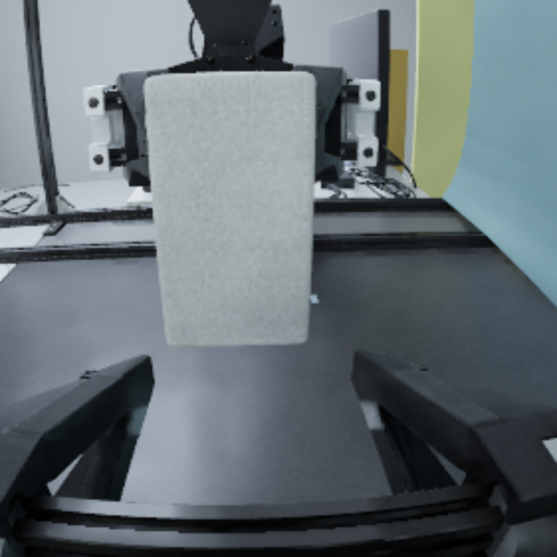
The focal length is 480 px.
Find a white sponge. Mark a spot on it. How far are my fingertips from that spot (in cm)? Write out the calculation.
Where the fingertips would meet: at (252, 359), depth ≈ 15.4 cm
White sponge: at (228, 278), depth ≈ 17.8 cm
Ahead = object depth - fingertip depth = 17.8 - 15.4 = 2.4 cm
Right of the fingertips ≈ -0.8 cm
Down from the fingertips ≈ -2.6 cm
Straight-line distance = √(ahead² + right² + down²) = √(2.4² + (-0.8)² + (-2.6)²) = 3.6 cm
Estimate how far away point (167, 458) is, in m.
0.324
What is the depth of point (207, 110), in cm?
15.2
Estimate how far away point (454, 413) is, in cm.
8.5
